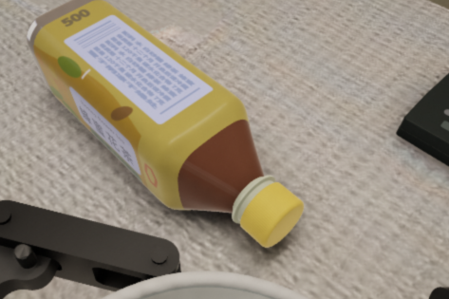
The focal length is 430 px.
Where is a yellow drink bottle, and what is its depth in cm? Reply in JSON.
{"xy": [202, 156], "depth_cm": 21.6}
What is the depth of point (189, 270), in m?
0.239
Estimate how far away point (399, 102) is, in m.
0.294
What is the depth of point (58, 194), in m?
0.269
